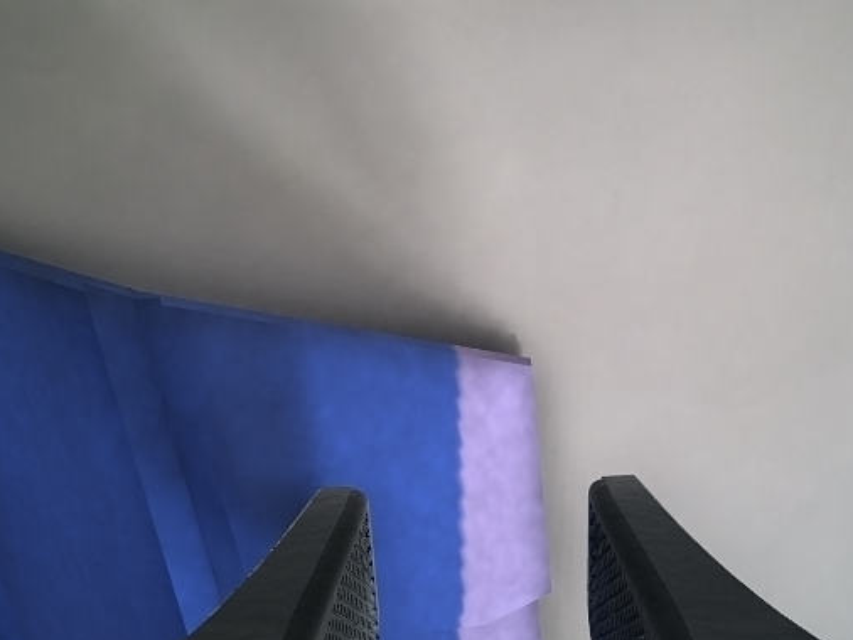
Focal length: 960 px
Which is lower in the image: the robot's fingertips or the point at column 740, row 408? the robot's fingertips
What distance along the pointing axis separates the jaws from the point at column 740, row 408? about 32 mm
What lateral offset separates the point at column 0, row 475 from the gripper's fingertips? left: 77 mm
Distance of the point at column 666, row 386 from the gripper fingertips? about 46 mm
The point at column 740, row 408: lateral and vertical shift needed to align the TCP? right: 42 mm, up: 3 mm
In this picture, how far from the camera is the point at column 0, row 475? about 155 mm
